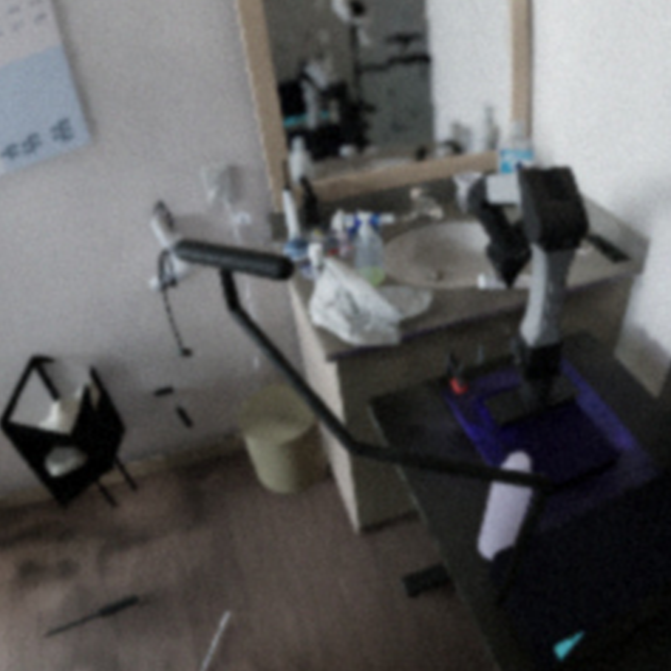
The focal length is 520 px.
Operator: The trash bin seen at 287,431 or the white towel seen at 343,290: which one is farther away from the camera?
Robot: It's the trash bin.
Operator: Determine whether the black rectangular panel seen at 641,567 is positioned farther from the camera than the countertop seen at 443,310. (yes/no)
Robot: No.
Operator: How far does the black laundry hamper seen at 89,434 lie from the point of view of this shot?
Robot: Its depth is about 4.9 ft.
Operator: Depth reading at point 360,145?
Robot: It's 4.7 ft away.
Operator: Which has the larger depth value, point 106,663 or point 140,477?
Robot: It would be point 140,477.
